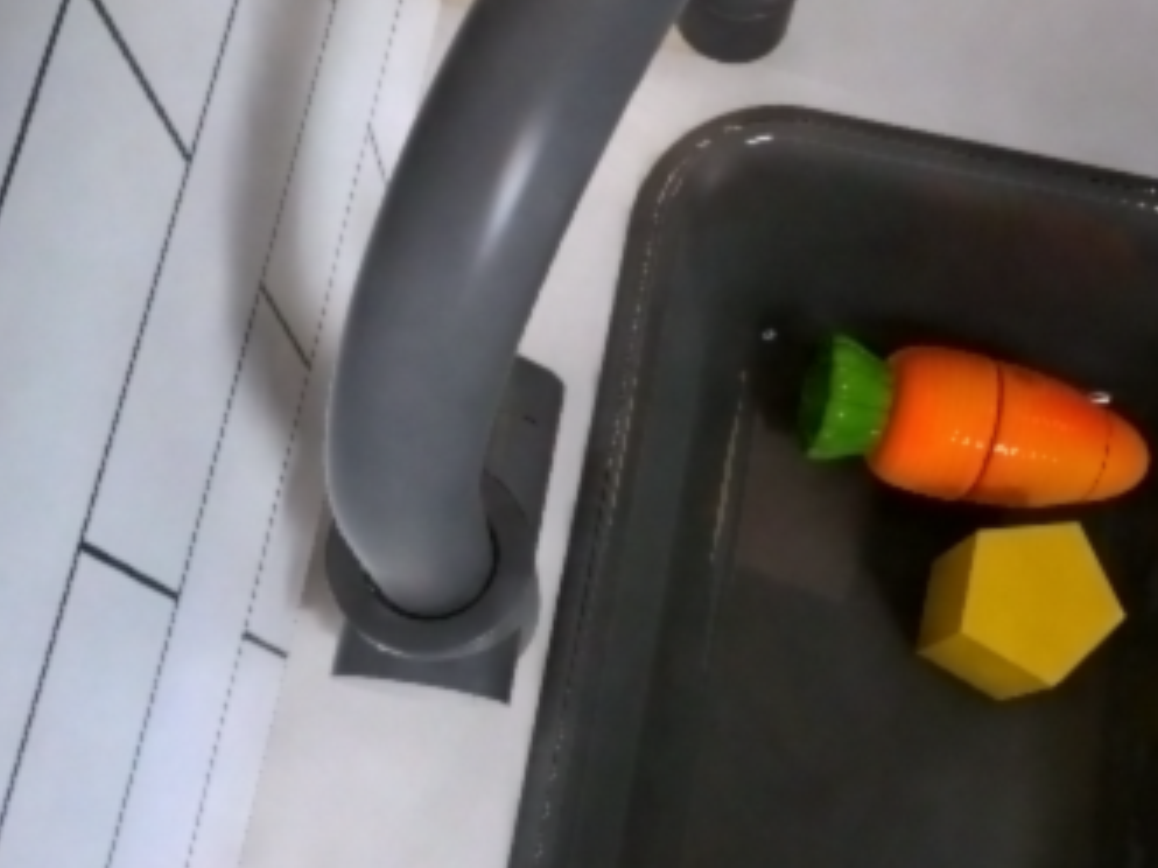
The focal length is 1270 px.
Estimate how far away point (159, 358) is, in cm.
15.8
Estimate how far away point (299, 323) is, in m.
0.22
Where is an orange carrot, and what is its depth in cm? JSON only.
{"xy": [949, 397], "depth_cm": 30.1}
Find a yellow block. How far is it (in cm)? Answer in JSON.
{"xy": [1058, 596], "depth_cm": 29.2}
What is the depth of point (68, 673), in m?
0.15
